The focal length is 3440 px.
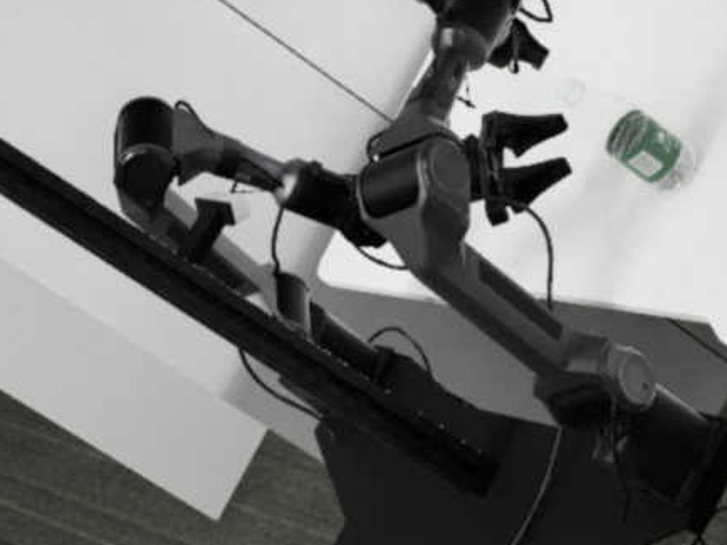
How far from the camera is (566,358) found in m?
3.235

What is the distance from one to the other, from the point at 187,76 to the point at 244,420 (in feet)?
4.871

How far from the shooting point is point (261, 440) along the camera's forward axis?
5.523m

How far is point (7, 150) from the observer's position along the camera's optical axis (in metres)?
3.260

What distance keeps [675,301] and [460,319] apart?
0.799m

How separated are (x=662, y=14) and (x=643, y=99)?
0.119 m

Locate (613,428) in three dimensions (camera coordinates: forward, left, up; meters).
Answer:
(3.236, -0.235, -0.147)

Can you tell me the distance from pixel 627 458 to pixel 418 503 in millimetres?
435

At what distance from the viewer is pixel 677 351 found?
450.9 cm

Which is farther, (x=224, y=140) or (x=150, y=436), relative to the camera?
(x=150, y=436)

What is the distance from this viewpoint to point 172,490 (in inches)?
214.56

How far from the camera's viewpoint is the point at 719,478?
130.76 inches

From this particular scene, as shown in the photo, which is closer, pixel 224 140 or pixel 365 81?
pixel 224 140

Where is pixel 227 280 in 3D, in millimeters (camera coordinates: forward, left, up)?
(3743, 148, -9)

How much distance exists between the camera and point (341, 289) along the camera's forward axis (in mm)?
4242

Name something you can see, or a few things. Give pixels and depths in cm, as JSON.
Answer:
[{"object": "clear water bottle", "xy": [655, 145], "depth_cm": 362.2}]

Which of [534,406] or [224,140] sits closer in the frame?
[224,140]

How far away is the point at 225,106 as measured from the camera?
4126mm
